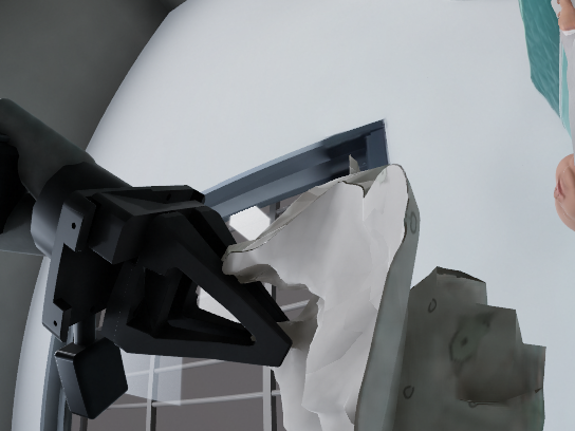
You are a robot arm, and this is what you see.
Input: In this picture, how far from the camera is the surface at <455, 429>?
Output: Around 11.9cm.
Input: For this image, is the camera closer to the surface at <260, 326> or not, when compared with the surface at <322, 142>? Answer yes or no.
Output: yes
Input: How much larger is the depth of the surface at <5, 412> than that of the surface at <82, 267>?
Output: Around 111.7cm, I think.
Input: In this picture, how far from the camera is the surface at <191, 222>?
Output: Estimated at 18.5cm.
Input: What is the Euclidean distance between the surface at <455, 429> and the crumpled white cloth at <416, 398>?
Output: Roughly 2.0cm.
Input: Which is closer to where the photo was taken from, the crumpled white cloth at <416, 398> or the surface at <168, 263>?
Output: That would be the crumpled white cloth at <416, 398>.
